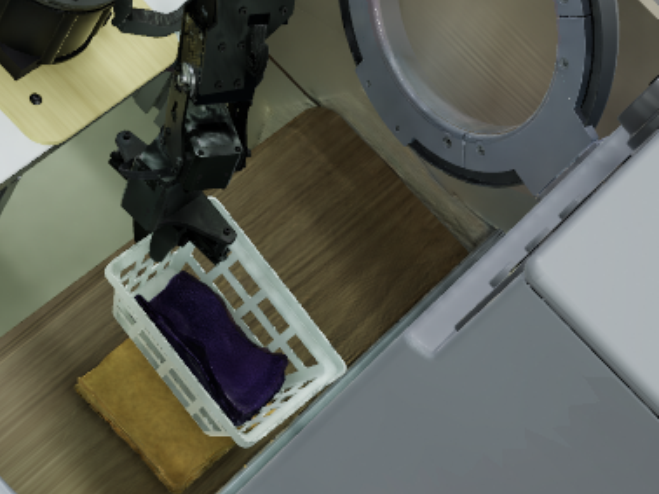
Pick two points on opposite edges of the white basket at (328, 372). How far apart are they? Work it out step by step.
Real size ≈ 10.0 cm
Opposite edges: (157, 372), (278, 277)
Size in pixels = √((278 - 157)² + (372 - 277)²) = 154 px
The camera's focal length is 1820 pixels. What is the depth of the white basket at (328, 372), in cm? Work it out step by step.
Distance from the camera = focal length · real size / size in pixels = 1820 · 10.0 / 154 = 118.2 cm
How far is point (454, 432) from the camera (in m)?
0.865
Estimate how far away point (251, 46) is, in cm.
100.6
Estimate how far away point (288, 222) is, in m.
1.330
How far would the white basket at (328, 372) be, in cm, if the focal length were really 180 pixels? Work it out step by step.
Distance from the camera = focal length · real size / size in pixels = 180 · 10.0 / 154 = 11.7 cm
